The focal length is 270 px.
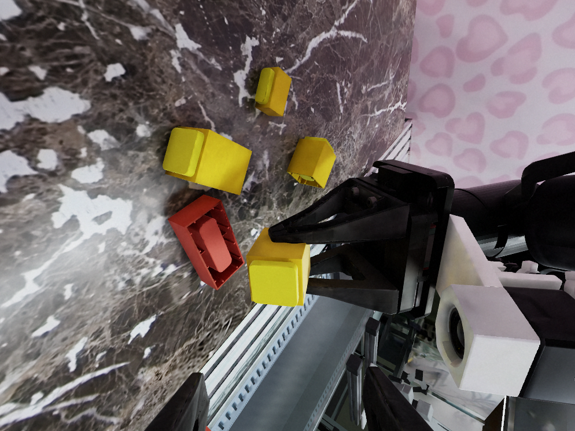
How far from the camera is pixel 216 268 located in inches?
7.87

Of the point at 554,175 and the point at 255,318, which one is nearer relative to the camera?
the point at 554,175

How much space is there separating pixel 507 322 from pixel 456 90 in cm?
60.9

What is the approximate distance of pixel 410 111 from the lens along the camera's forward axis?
625mm

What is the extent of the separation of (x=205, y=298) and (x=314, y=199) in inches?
7.10

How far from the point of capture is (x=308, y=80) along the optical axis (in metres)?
0.267

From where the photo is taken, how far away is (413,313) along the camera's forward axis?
0.186 m

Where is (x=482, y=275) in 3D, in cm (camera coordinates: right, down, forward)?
(8.5, 2.6, 11.6)

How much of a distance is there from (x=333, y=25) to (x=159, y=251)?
278mm

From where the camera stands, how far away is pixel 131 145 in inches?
5.91

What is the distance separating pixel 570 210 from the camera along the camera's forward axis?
14.8 centimetres

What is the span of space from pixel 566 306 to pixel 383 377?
79 mm

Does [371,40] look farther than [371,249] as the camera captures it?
Yes

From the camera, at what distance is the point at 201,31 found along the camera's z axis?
6.57 inches

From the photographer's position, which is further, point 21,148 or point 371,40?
point 371,40

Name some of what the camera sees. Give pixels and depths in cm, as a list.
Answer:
- yellow toy brick [268, 273]: 14.5 cm
- long red toy brick [196, 235]: 18.4 cm

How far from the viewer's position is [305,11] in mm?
240

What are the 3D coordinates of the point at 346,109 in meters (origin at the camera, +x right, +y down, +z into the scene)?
(0.076, -0.139, 0.348)
